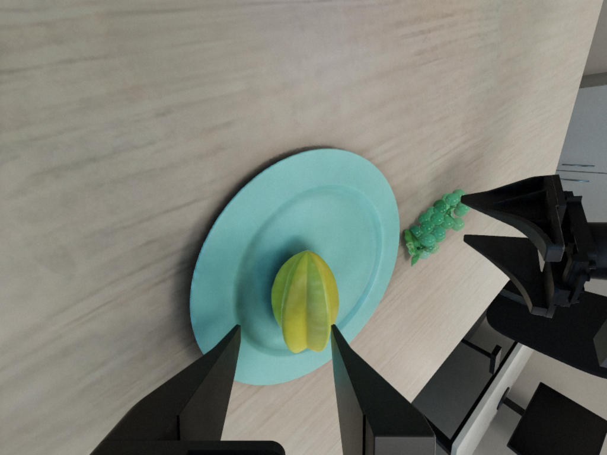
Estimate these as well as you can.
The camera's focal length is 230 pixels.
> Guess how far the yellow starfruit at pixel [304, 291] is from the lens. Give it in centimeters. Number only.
18.3
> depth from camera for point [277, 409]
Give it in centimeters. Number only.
27.9
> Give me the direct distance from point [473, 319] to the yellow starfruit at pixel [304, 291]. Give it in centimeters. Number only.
70.4
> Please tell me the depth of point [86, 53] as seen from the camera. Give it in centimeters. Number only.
11.6
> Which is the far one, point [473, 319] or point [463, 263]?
point [473, 319]
